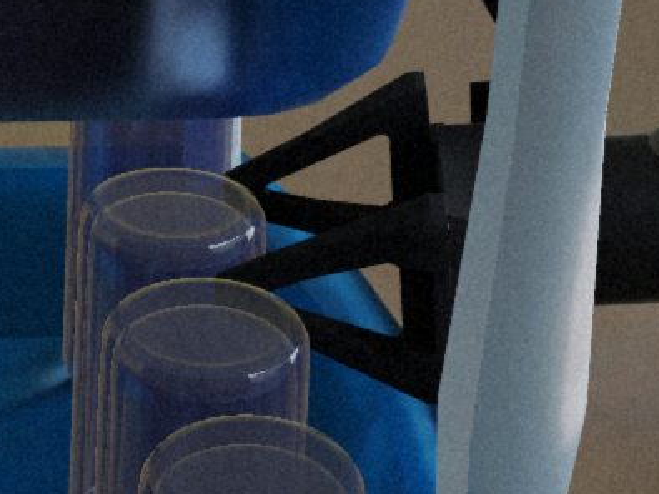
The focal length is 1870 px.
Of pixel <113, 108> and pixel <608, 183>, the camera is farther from pixel <608, 183>.
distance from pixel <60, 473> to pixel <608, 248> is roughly 23.8 centimeters
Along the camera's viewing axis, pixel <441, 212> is 56.9 centimeters out.
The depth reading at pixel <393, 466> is 61.8 centimeters.
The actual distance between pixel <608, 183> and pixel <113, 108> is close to 25.8 centimeters.
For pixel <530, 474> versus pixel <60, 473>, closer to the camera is pixel <530, 474>.
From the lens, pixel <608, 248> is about 60.2 centimeters away.
